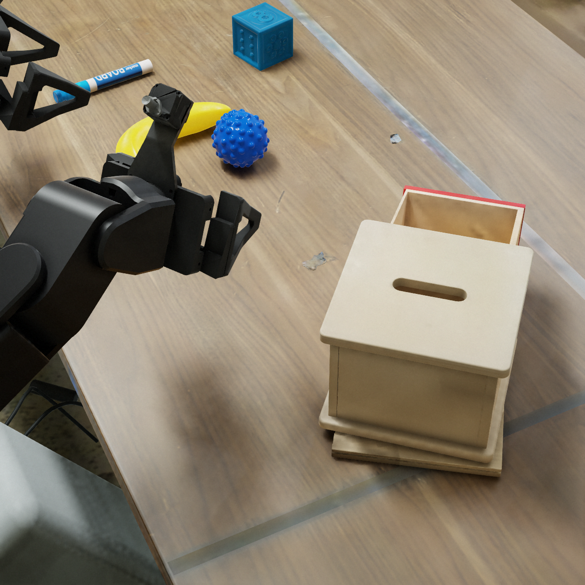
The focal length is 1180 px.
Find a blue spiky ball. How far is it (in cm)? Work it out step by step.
Pixel: (229, 138)
Edges: (215, 128), (267, 149)
Size in pixels = sqrt((267 - 215)**2 + (149 - 128)**2) = 56 px
Physical size ~ 6.1 cm
Depth = focal length * physical size / size in pixels = 1180 * 6.1 / 56 = 128.5 cm
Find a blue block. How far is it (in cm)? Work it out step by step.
Pixel: (265, 44)
Edges: (261, 3), (264, 69)
Size in pixels = sqrt((264 - 261)**2 + (69 - 3)**2) = 66 px
Physical size ~ 8.4 cm
Depth = focal length * physical size / size in pixels = 1180 * 8.4 / 66 = 150.2 cm
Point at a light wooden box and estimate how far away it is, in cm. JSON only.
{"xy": [438, 361], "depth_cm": 90.3}
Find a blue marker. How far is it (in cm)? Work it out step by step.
Pixel: (112, 79)
Edges: (89, 85), (152, 64)
Size in pixels = sqrt((152 - 89)**2 + (85 - 64)**2) = 66 px
Physical size ~ 8.4 cm
Depth = focal length * physical size / size in pixels = 1180 * 8.4 / 66 = 150.2 cm
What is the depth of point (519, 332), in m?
1.10
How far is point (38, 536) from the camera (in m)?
1.47
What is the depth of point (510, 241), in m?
1.03
